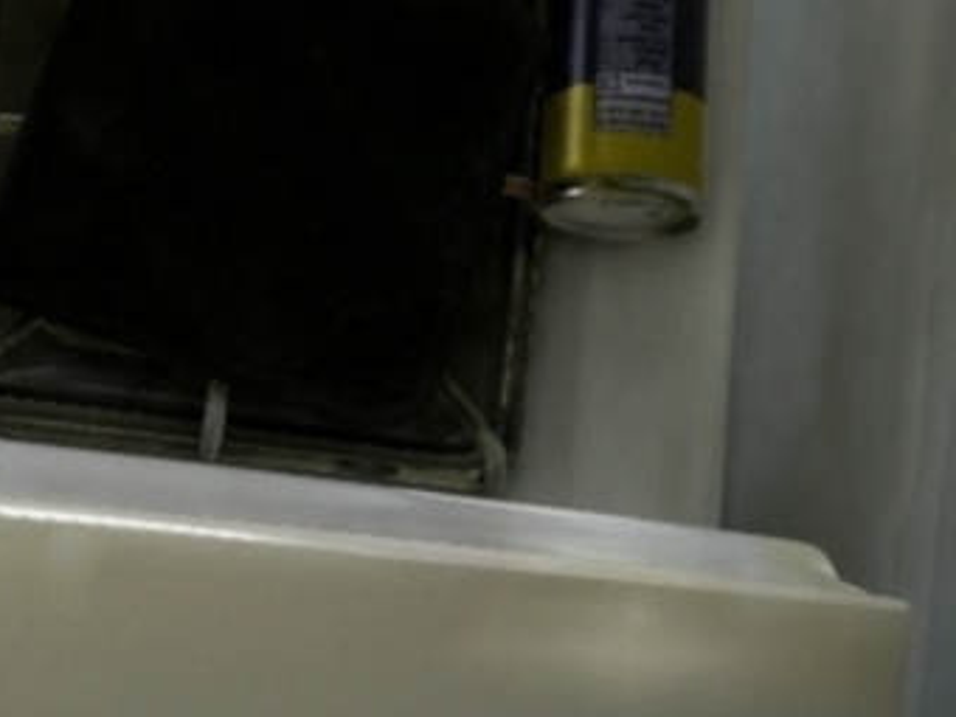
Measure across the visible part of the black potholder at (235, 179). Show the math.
Physical size ≈ 16.9 cm
Endpoints: (28, 109), (477, 261)
Size in pixels = √((477 − 28)² + (261 − 109)²) = 474 px
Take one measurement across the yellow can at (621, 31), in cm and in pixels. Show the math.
Physical size ≈ 5.8 cm
Endpoints: (548, 29), (710, 34)
Size in pixels = √((710 − 548)² + (34 − 29)²) = 162 px
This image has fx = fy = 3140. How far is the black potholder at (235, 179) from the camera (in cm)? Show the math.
Depth = focal length × physical size ÷ size in pixels = 3140 × 16.9 ÷ 474 = 112.0 cm
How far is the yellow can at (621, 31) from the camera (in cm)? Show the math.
Depth = focal length × physical size ÷ size in pixels = 3140 × 5.8 ÷ 162 = 112.4 cm
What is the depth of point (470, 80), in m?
1.133
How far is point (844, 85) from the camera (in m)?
1.288
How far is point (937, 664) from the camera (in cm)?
104.8
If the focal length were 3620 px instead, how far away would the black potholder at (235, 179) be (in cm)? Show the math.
Depth = focal length × physical size ÷ size in pixels = 3620 × 16.9 ÷ 474 = 129.1 cm
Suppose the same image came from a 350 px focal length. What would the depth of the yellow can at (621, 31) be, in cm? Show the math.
Depth = focal length × physical size ÷ size in pixels = 350 × 5.8 ÷ 162 = 12.5 cm
